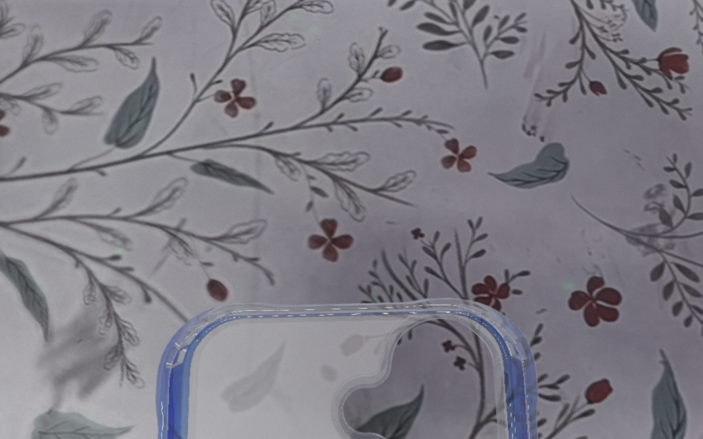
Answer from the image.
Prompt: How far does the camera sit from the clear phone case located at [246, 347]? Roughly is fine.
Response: 9 cm, roughly.

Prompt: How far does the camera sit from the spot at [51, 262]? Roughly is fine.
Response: 14 cm, roughly.

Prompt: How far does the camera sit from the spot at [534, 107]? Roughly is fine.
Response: 15 cm, roughly.

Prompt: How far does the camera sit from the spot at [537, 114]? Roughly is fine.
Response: 15 cm, roughly.

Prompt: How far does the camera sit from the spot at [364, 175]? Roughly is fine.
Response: 15 cm, roughly.

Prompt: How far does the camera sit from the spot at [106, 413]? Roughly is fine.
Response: 13 cm, roughly.

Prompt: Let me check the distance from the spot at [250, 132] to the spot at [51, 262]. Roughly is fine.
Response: Straight line: 8 cm.

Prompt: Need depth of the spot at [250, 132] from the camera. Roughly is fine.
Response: I'd say 15 cm.

